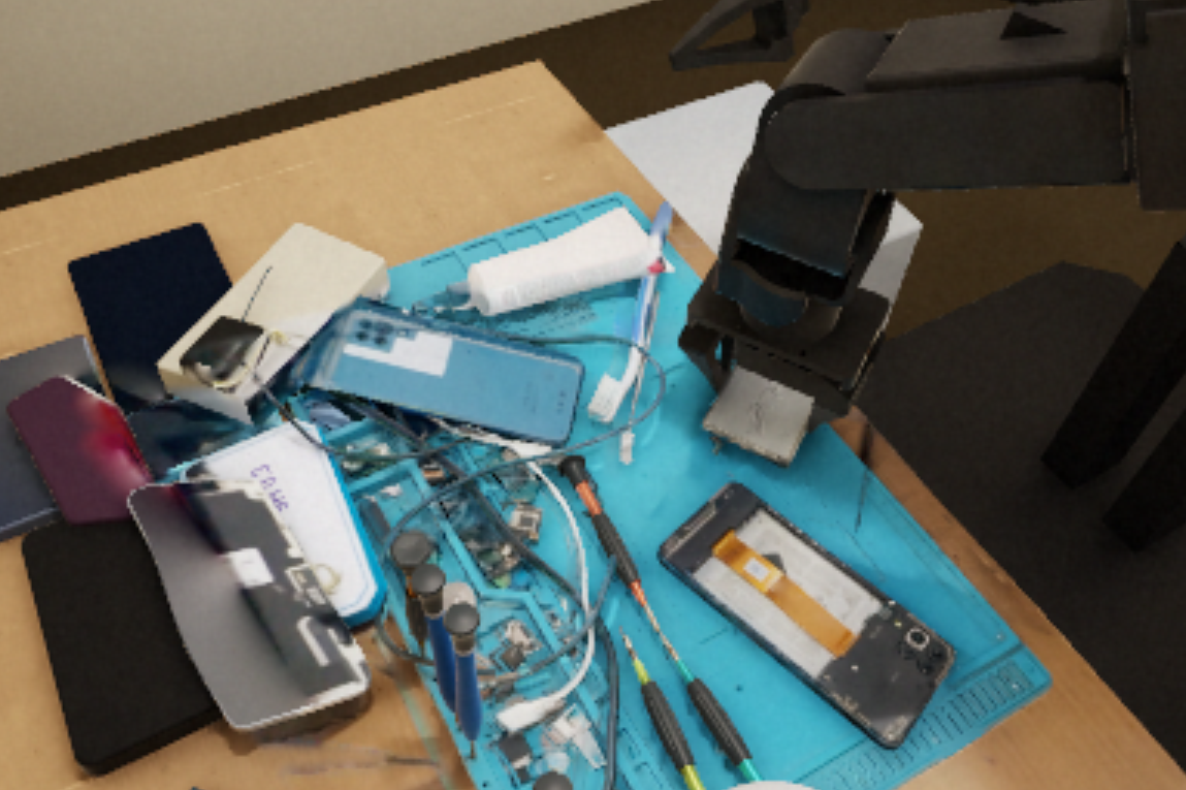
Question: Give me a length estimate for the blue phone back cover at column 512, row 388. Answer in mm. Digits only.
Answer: 153

